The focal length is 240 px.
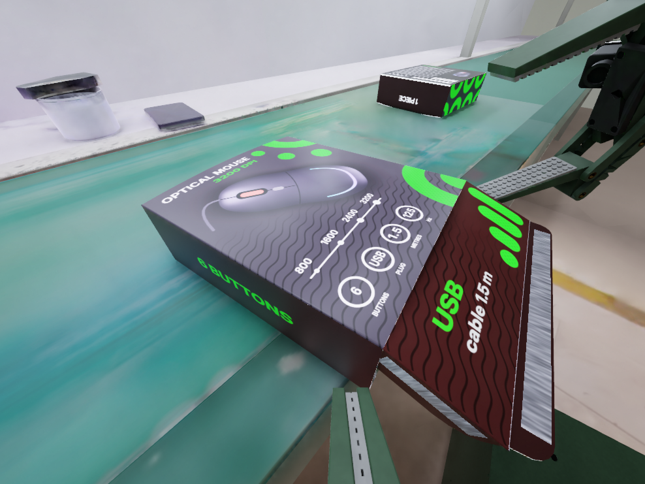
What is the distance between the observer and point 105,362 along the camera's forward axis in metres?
0.148

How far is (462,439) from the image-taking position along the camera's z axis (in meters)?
0.601

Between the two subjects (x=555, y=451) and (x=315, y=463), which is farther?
(x=315, y=463)

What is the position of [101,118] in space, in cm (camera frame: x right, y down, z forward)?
(-35.3, -19.7, 39.5)

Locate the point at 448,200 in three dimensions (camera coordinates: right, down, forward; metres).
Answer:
(0.085, -0.028, 0.162)

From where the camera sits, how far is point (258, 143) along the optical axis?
39.4 cm

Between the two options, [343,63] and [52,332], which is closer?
[52,332]

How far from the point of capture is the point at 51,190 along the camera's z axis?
0.291 m

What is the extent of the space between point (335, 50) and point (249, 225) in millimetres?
1040

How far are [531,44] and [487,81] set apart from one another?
0.816 metres

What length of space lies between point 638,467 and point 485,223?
2.297 feet

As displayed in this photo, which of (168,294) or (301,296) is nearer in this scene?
(301,296)

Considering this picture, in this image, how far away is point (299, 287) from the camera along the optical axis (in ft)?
0.378

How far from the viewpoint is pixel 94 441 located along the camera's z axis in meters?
0.121

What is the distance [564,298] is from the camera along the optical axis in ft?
3.507

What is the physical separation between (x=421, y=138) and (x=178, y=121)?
16.23 inches

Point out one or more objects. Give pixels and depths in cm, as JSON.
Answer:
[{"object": "dark rectangular slab", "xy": [161, 112], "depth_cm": 46.5}, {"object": "white container", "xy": [89, 108], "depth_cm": 37.7}]

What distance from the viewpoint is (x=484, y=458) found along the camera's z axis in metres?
0.473
